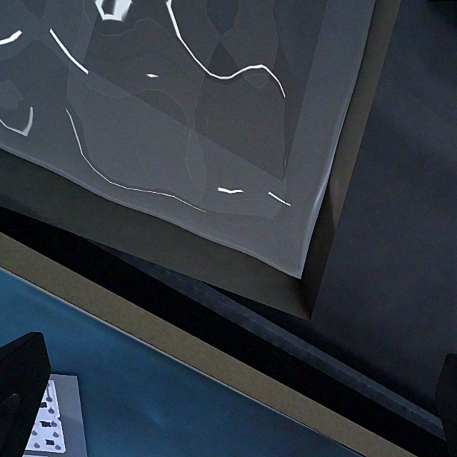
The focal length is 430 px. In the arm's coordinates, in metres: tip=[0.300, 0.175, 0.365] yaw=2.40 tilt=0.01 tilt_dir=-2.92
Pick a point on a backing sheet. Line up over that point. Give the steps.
Backing sheet: pixel (75, 442)
Where the gripper would land: (247, 93)
Offset right in the picture ~ -0.121 m
Offset up in the picture ~ -0.218 m
Picture right, in the arm's axes = (cos(yaw), sin(yaw)) = (cos(2.40), sin(2.40)) = (-0.737, 0.675)
Picture up, in the arm's axes = (-sin(yaw), cos(yaw)) = (-0.675, -0.737)
Move = offset right * picture right + offset up * picture up = -0.121 * (-0.737, 0.675) + (-0.218) * (-0.675, -0.737) = (0.236, 0.079) m
New position = tip + move = (0.300, 0.175) + (0.236, 0.079) = (0.536, 0.254) m
Distance to move = sqrt(0.236**2 + 0.079**2) = 0.249 m
Lined up already (within 0.02 m)? 0.249 >= 0.02, so no
